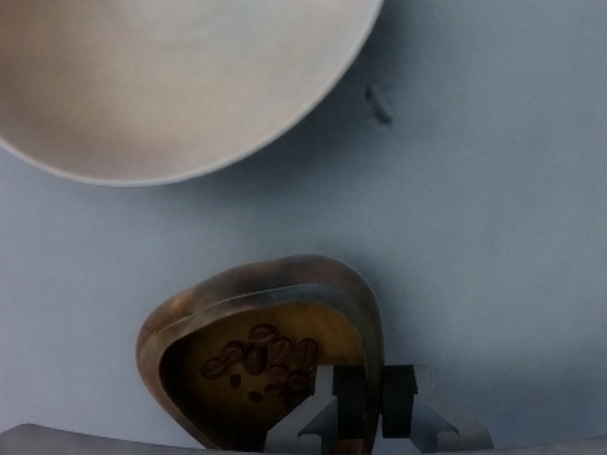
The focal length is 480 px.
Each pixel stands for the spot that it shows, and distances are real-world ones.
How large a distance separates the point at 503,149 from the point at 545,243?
4.6 cm

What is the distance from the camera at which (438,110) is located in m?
0.16

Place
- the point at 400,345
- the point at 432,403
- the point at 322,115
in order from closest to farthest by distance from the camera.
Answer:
the point at 432,403, the point at 322,115, the point at 400,345

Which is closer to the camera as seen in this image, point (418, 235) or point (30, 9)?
point (30, 9)

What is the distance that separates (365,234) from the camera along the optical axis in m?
0.18

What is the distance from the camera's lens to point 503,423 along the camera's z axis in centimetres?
21.5

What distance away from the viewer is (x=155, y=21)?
0.469ft

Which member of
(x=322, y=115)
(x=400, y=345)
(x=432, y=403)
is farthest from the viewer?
(x=400, y=345)

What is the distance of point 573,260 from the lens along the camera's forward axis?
0.18m

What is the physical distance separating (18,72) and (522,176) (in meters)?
0.18

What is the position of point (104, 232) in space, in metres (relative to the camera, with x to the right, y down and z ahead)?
(-0.076, 0.002, 0.172)

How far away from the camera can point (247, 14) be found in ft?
0.46

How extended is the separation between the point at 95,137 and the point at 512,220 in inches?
5.96

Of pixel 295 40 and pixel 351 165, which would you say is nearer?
pixel 295 40

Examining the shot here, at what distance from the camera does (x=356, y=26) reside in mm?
100

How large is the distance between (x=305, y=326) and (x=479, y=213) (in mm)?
80

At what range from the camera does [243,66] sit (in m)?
0.14

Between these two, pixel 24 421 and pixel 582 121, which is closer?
pixel 582 121

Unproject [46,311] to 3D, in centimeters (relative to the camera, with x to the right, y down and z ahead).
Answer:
(-11.0, 3.5, 18.3)

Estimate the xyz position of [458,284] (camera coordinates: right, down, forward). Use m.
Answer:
(0.063, 0.023, 0.185)

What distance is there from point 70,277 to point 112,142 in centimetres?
8.2

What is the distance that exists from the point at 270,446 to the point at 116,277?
0.10 meters

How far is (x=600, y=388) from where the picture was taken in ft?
0.70
